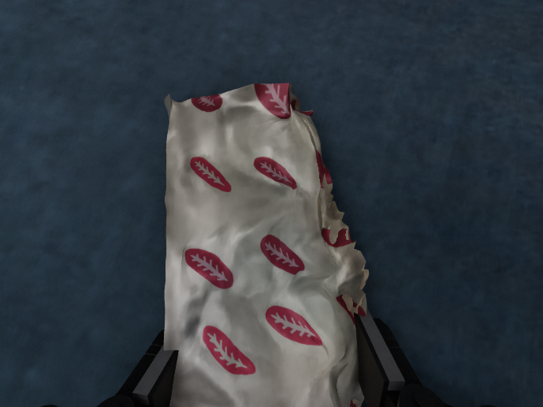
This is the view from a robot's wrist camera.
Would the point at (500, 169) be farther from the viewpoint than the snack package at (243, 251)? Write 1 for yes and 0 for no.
1

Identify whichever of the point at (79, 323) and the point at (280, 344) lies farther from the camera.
point at (79, 323)

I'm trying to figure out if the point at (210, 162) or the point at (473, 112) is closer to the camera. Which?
point at (210, 162)

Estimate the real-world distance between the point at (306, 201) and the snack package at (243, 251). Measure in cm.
3.7

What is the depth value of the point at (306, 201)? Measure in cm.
12.5

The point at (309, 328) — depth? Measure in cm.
10.8

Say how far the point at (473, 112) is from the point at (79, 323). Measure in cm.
23.8

